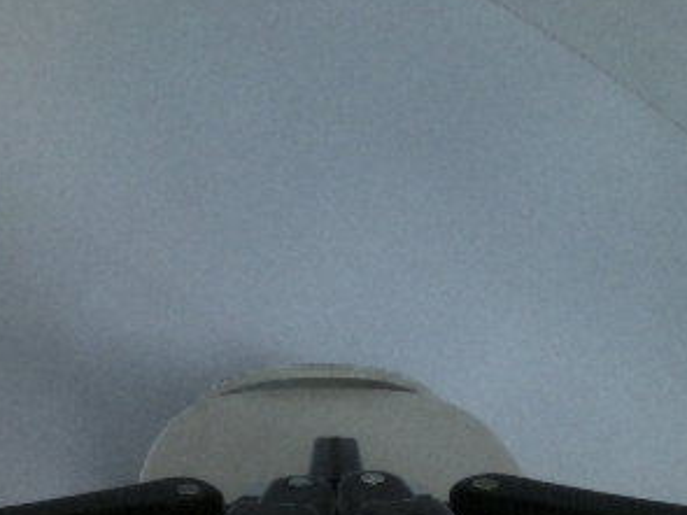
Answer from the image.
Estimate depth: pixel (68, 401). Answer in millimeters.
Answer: Close to 348 millimeters.
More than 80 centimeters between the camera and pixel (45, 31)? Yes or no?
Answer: no
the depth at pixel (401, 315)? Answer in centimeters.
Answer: About 37.9 centimeters from the camera.
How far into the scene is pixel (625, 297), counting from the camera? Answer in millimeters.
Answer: Maybe 397 millimeters.
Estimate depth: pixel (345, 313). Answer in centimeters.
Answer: Around 37.6 centimeters.
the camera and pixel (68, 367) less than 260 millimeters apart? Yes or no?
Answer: no
